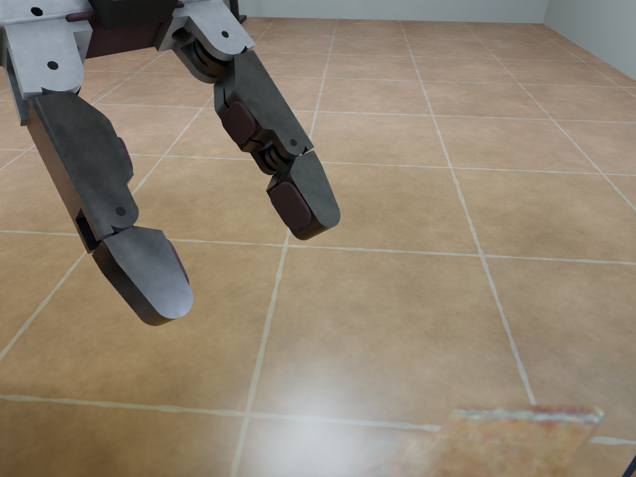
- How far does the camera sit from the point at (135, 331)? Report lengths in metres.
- 1.16m or so.
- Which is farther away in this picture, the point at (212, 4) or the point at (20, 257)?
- The point at (20, 257) is farther.
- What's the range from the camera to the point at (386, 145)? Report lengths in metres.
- 2.10m, roughly.
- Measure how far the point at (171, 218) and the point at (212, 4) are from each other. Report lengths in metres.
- roughly 1.35m
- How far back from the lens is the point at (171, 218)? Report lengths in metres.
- The point at (171, 218) sits about 1.58m away.
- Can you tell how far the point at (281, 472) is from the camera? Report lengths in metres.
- That's 0.87m.
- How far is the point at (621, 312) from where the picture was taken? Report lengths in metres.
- Roughly 1.23m.
